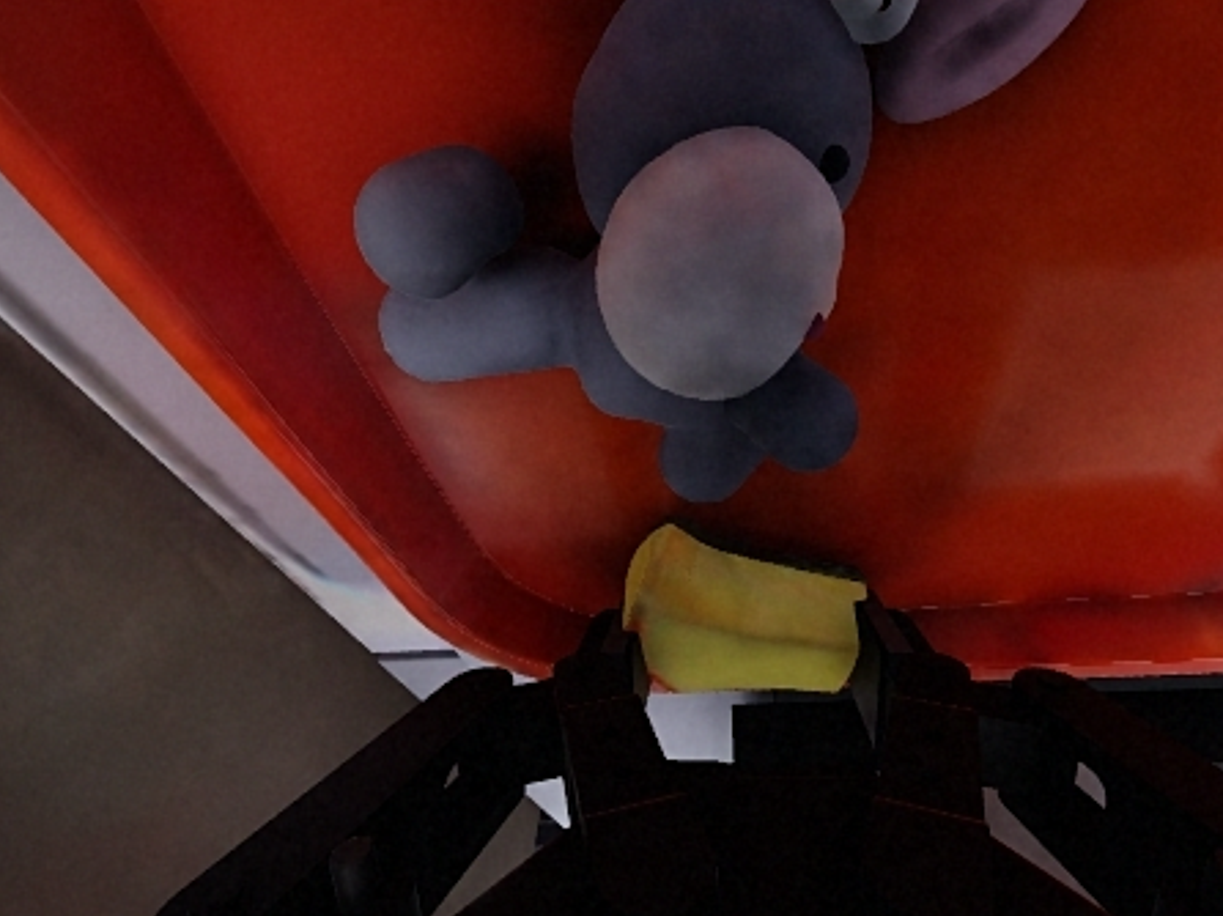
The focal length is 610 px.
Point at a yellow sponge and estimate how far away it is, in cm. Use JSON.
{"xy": [695, 629], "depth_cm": 13.0}
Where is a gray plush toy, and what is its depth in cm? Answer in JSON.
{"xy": [763, 83], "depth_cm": 5.2}
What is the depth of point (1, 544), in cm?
11.7
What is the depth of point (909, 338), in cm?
10.2
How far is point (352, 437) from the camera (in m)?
0.111
